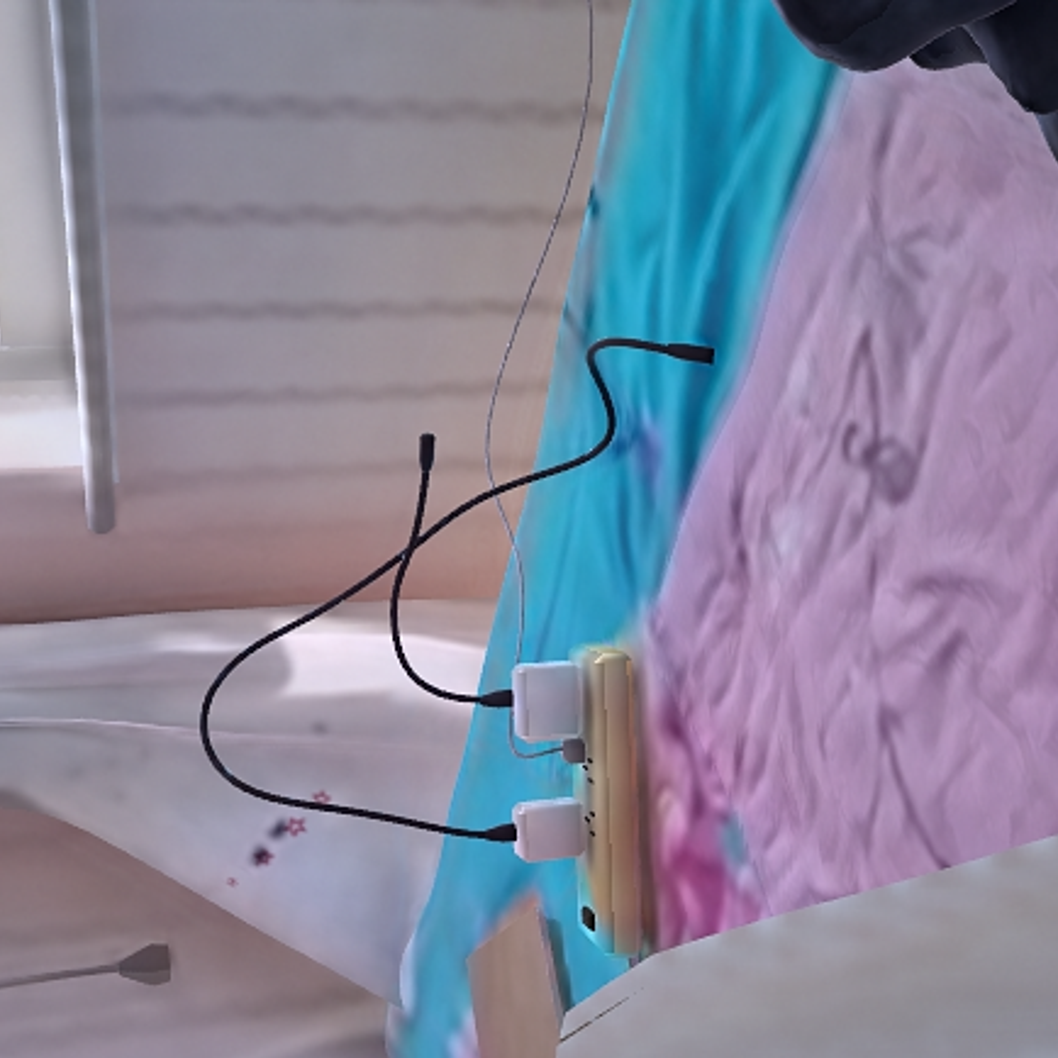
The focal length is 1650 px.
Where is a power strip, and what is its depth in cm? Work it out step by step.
Pixel: (603, 893)
Edges: (600, 643), (611, 957)
Size in pixels = sqrt((611 - 600)^2 + (957 - 643)^2) = 314 px
Physical size ≈ 18.6 cm
Depth = focal length * physical size / size in pixels = 1650 * 18.6 / 314 = 97.7 cm
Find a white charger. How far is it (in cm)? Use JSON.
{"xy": [532, 842], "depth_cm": 98.6}
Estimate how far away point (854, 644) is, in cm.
66.0
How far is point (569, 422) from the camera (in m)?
1.020
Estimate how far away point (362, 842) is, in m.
1.739
